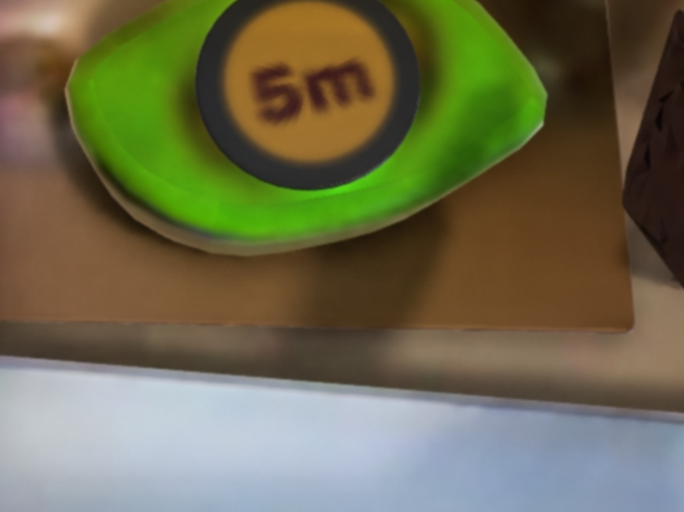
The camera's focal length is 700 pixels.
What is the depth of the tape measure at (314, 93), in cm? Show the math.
Actual span: about 6.7 cm
Edge pixels: (111, 195), (484, 9)
Apparent span = sqrt((484 - 111)^2 + (195 - 9)^2) = 417 px
Depth = focal length * actual span / apparent span = 700 * 6.7 / 417 = 11.2 cm
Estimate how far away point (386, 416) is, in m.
0.076
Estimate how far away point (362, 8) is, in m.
0.112
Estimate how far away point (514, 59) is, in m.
0.114
